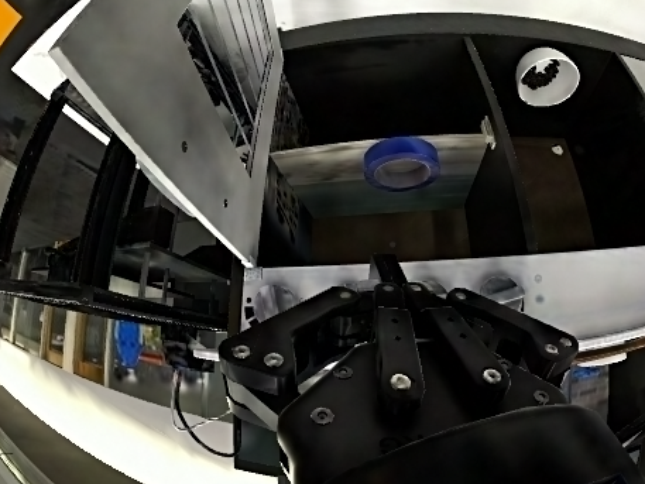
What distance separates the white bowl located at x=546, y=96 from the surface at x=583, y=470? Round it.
61 cm
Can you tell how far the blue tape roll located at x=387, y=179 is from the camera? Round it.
44 cm
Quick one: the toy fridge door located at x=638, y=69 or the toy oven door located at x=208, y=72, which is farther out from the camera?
the toy fridge door
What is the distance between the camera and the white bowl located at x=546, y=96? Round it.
42 cm
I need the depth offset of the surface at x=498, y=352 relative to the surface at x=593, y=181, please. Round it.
-35 cm
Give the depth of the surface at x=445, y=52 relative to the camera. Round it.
41 cm
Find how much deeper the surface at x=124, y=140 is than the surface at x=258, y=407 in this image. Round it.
4 cm
